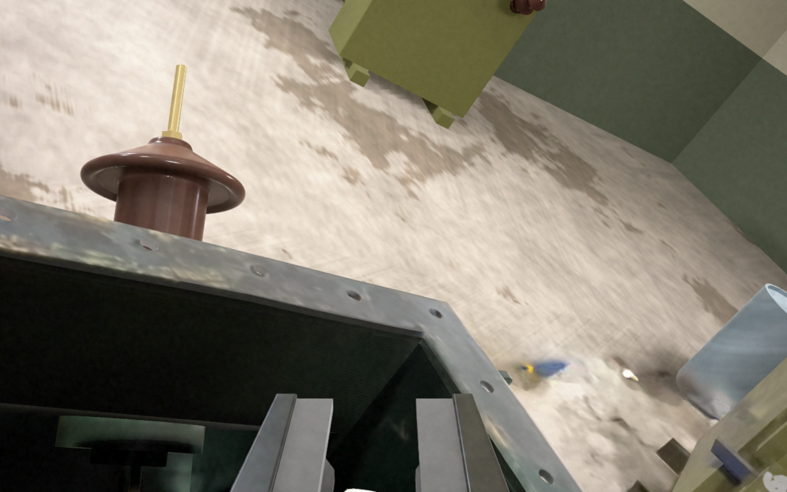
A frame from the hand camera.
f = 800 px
The lateral move that lines the hand up with pixel [149, 304] is 0.115 metres to the left.
To reach pixel [46, 323], the hand has to go left.
To bring the tool in line with pixel [407, 415], nudge it right.
Moving straight along its axis, the tool tip reaches the level of pixel [149, 304] after 0.220 metres.
The fingertips would draw level with pixel [46, 323] after a forward move of 0.203 metres.
Measured along the approach axis, the fingertips are short of pixel [407, 415] by 0.292 metres.
